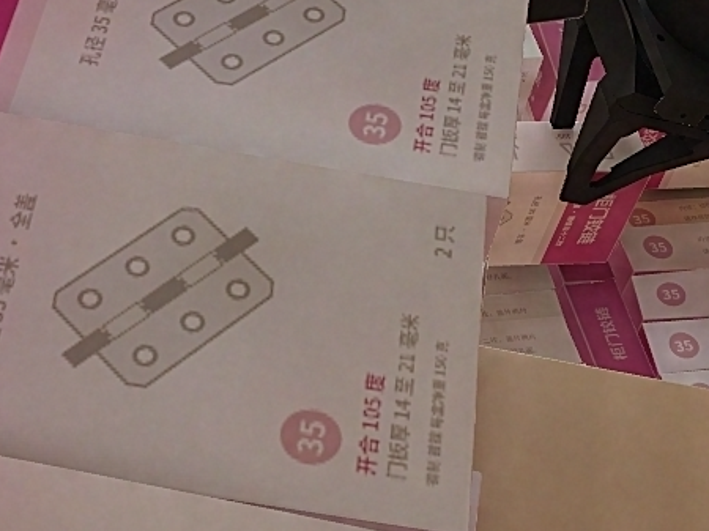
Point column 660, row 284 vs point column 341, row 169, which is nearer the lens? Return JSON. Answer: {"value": "point column 341, row 169"}
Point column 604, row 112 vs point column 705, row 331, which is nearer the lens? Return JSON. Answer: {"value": "point column 604, row 112"}
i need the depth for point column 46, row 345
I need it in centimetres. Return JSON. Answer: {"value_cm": 27.0}
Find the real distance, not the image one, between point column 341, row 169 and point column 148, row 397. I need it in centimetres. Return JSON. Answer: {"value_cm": 5.7}
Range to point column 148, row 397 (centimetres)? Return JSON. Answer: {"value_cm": 26.8}
